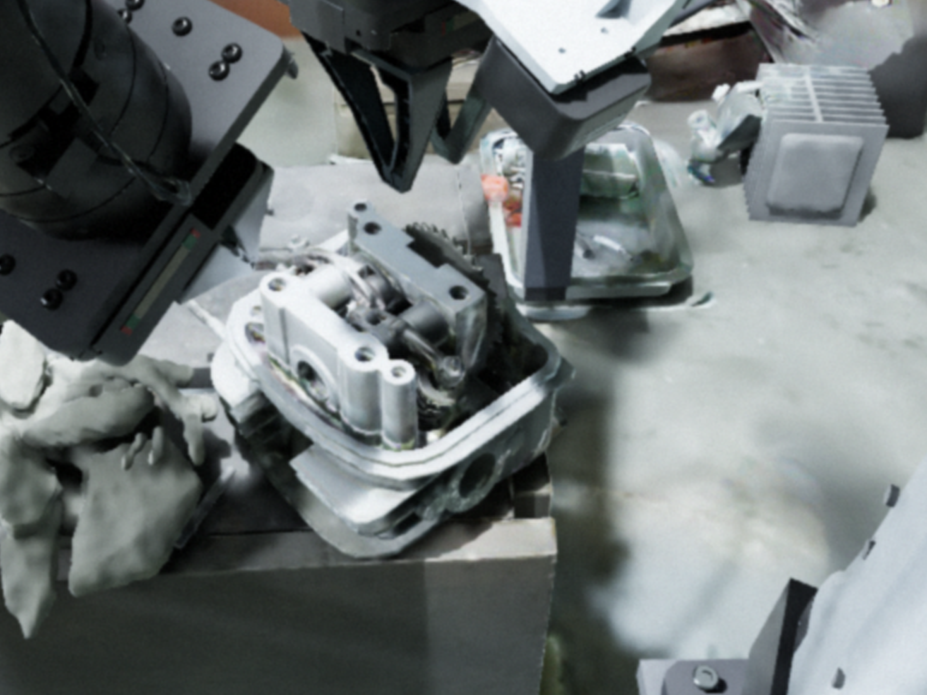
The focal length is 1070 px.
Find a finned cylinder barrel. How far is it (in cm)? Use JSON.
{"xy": [814, 113], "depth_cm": 104.2}
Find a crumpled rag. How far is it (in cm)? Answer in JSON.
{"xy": [101, 447], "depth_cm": 48.0}
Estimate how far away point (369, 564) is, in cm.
46.5
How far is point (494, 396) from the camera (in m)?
0.459
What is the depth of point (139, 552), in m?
0.450
